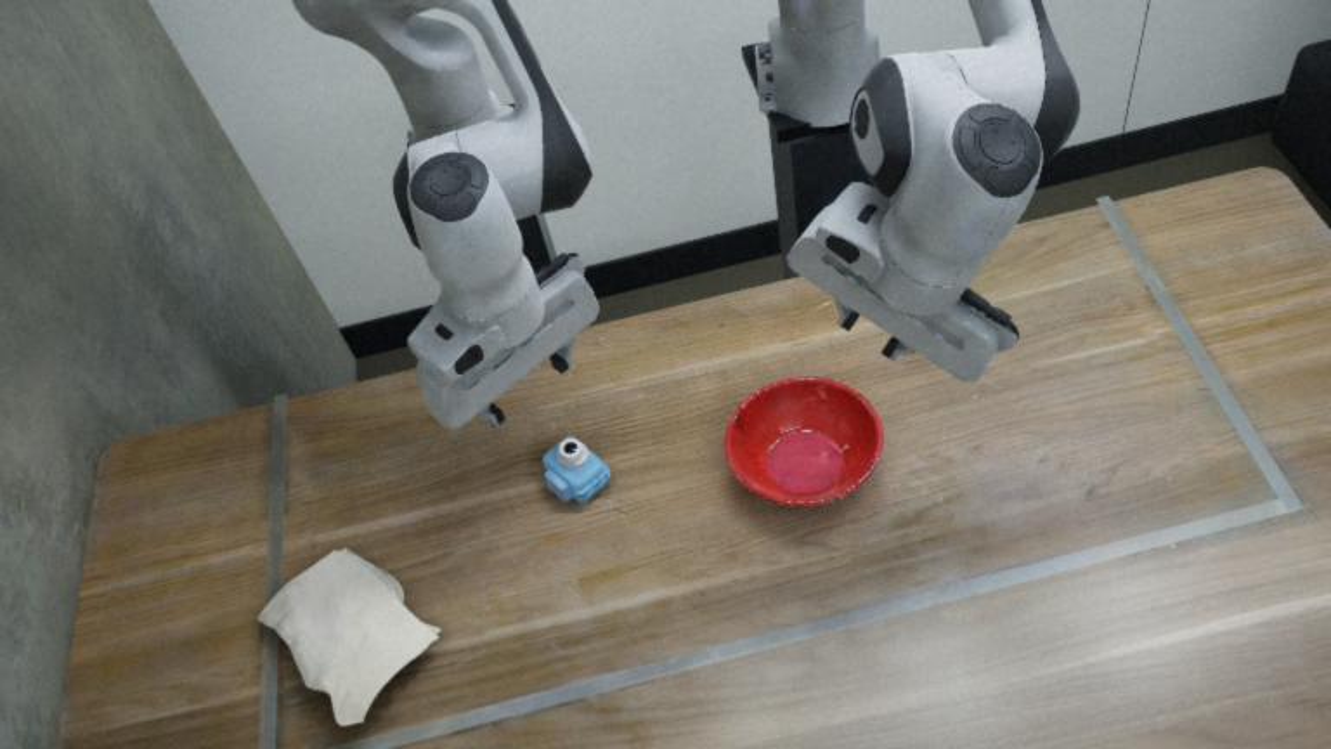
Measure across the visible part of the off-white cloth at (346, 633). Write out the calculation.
Actual size: about 13.6 cm
Edges: (301, 674), (400, 585)
Size in the image = sqrt((400 - 301)^2 + (674 - 585)^2) = 133 px
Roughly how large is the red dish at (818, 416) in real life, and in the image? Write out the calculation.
Actual size: about 16.6 cm
Edges: (724, 441), (883, 441)
Size in the image = 883 - 724 = 159 px
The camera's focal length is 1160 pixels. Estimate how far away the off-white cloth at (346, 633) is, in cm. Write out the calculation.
Distance = focal length * actual size / size in the image = 1160 * 13.6 / 133 = 118.6 cm
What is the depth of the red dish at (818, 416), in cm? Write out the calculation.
Distance = focal length * actual size / size in the image = 1160 * 16.6 / 159 = 121.1 cm
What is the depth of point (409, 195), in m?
0.989
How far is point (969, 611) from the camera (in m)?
1.127
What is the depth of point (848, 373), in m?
1.328
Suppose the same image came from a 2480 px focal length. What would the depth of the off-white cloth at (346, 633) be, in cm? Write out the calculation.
Distance = focal length * actual size / size in the image = 2480 * 13.6 / 133 = 253.6 cm
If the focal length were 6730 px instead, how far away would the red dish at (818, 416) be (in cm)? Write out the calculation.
Distance = focal length * actual size / size in the image = 6730 * 16.6 / 159 = 702.6 cm
